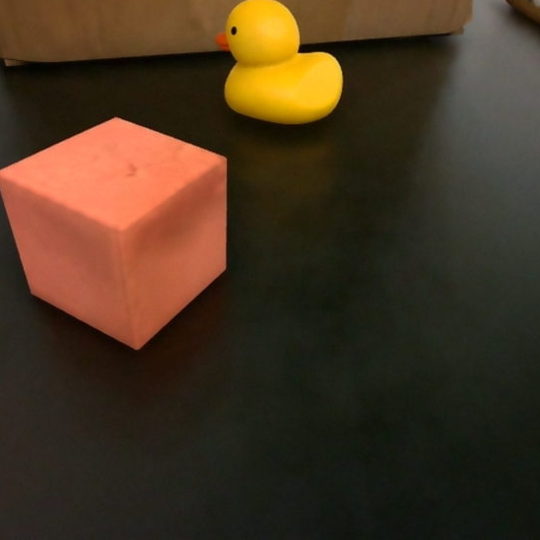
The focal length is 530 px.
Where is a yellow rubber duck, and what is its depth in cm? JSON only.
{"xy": [259, 82], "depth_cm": 20.3}
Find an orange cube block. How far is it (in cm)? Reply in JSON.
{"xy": [118, 260], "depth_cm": 10.3}
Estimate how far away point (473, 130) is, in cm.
23.5
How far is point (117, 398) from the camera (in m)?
0.109
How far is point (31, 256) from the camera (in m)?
0.119
